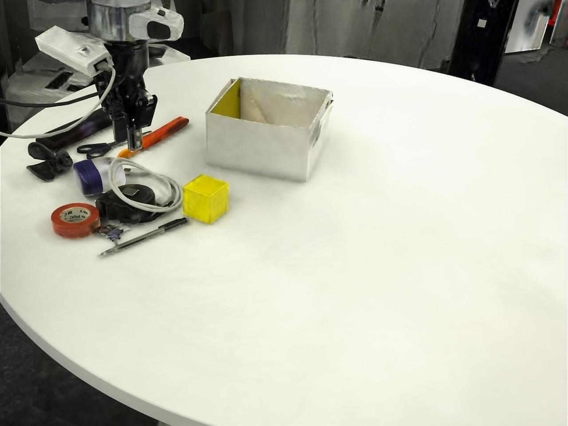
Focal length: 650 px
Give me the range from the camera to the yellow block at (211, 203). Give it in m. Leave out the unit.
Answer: 0.942
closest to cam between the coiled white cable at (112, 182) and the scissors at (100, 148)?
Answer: coiled white cable
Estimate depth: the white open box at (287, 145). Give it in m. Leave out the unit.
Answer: 1.055
